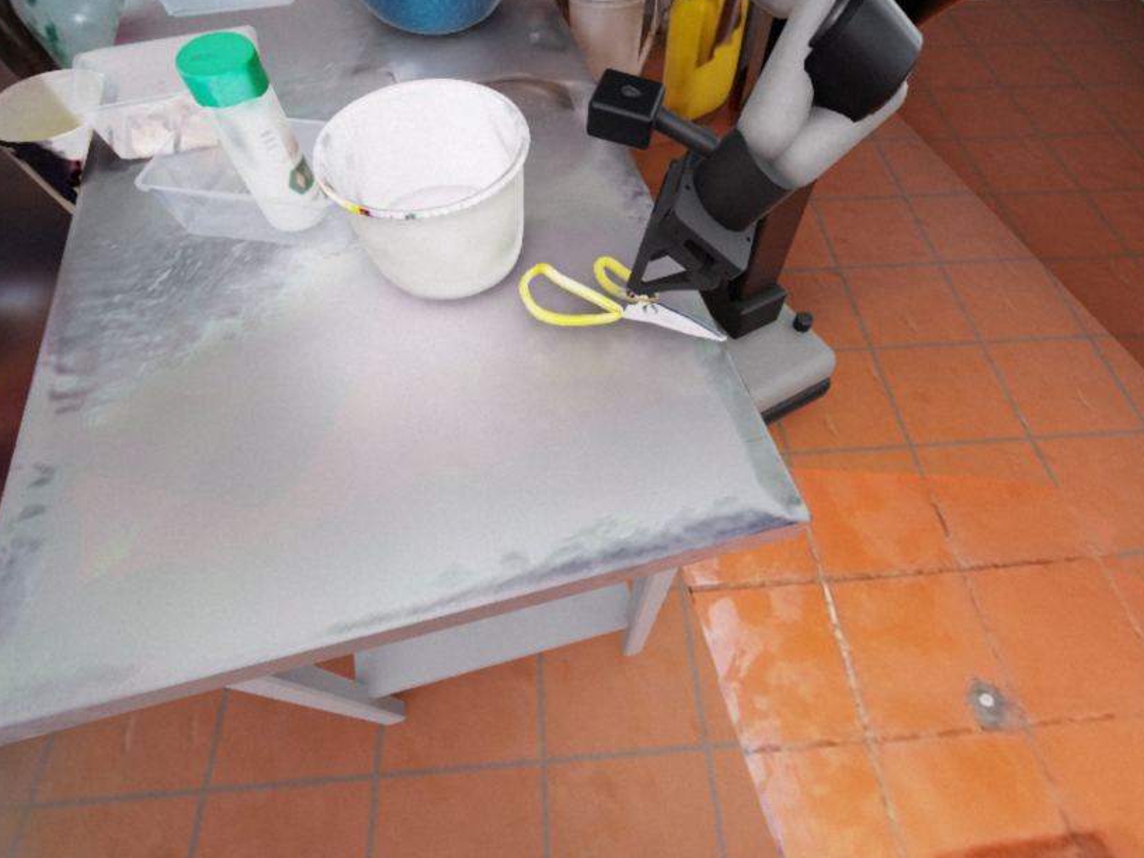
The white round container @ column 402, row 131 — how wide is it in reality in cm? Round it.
17 cm.
